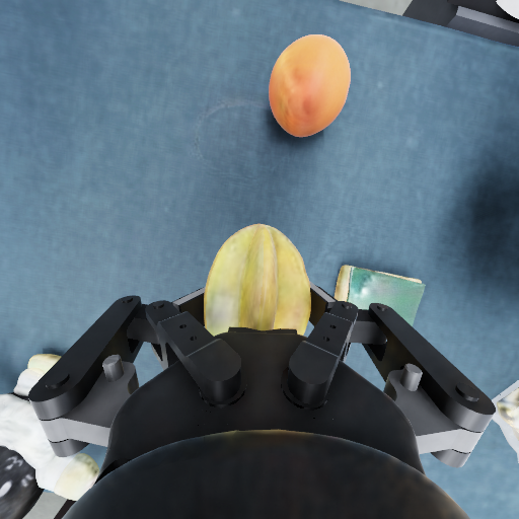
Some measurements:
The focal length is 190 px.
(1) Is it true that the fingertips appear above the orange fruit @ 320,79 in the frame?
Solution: no
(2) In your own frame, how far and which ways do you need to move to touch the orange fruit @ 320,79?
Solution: 51 millimeters right; 163 millimeters up; 65 millimeters forward
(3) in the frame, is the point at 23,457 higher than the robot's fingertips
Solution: no
